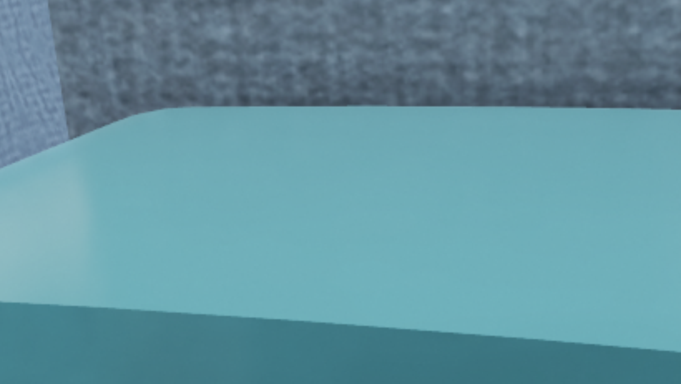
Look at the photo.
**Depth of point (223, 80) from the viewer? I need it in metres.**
0.178 metres

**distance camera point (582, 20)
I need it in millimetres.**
153 millimetres

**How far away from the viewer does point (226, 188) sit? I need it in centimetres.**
10.5 centimetres

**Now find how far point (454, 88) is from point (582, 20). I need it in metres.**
0.026 metres

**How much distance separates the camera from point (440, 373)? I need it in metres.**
0.066 metres

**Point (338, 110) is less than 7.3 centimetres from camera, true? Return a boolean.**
false

